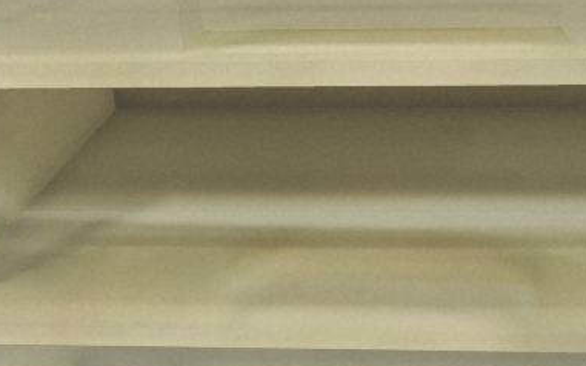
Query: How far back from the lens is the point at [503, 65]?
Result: Approximately 14.3 cm
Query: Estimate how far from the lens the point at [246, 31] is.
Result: Approximately 16.9 cm
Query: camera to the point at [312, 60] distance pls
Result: Approximately 14.7 cm
